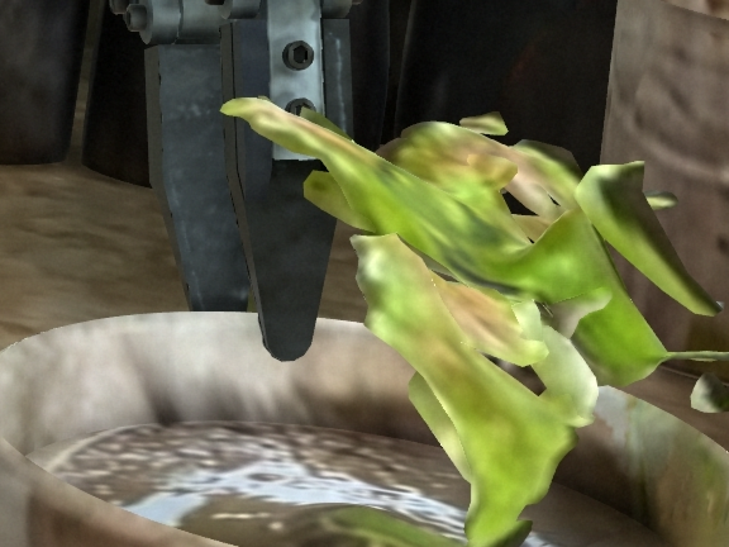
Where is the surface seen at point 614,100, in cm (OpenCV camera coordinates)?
(8.7, -6.0, 104.2)

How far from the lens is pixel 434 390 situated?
17.10 inches

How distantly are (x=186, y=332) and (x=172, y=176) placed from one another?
0.105 feet

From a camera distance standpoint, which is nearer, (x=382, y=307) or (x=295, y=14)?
(x=382, y=307)

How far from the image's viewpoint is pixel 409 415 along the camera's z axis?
22.52 inches

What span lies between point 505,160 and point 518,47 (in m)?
0.645

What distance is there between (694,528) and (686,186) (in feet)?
1.603

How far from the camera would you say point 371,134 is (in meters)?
1.192

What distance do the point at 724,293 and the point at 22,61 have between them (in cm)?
29.6

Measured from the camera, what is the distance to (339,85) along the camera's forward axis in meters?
0.527

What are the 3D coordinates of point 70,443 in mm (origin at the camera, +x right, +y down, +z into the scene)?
(-53, 31, 541)

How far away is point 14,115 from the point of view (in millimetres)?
1156

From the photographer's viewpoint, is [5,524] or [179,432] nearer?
[5,524]

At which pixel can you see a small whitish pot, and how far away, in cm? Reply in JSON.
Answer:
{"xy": [196, 457], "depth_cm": 54.4}

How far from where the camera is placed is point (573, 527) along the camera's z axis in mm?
539

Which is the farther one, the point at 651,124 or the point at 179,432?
the point at 651,124

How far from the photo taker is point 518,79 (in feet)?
3.740

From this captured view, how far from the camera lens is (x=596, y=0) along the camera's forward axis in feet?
3.681
